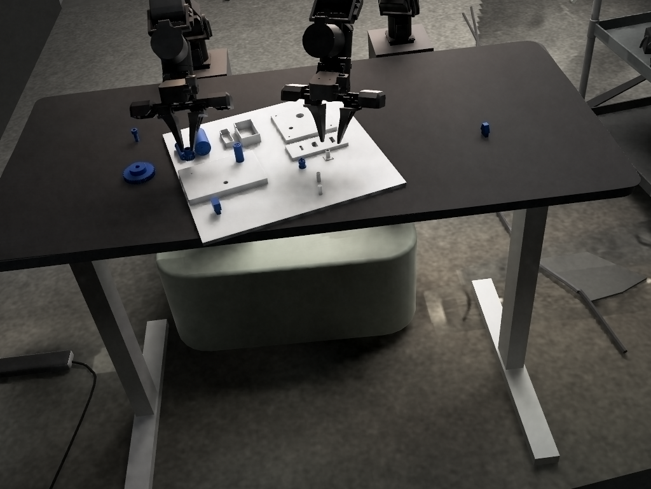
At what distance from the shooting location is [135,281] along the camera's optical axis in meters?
2.418

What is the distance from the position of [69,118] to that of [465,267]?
1320 mm

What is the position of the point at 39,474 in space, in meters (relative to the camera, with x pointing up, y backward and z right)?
(-0.608, -1.881, -0.759)

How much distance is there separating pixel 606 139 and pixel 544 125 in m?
0.119

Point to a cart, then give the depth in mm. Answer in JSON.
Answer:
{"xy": [630, 34], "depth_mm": 2459}

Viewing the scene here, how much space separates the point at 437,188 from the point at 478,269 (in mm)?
1090

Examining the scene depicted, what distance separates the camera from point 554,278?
7.411 ft

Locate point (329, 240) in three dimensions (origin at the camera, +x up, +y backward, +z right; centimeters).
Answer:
(1.0, -196.5, 1.1)

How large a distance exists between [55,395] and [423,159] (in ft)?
4.442

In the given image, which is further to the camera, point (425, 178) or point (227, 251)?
point (227, 251)

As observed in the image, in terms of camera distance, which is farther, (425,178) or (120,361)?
(120,361)

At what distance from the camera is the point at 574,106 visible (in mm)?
1450

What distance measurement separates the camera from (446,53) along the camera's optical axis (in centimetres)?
167.2

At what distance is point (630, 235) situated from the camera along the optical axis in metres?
2.377

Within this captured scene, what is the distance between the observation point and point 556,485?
1733mm

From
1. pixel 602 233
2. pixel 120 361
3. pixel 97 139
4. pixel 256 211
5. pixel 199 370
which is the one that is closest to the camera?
pixel 256 211

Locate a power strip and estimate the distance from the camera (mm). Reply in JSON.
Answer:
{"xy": [48, 363], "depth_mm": 2125}

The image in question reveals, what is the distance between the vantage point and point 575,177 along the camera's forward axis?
1273mm

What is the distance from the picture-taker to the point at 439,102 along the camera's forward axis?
1507 mm
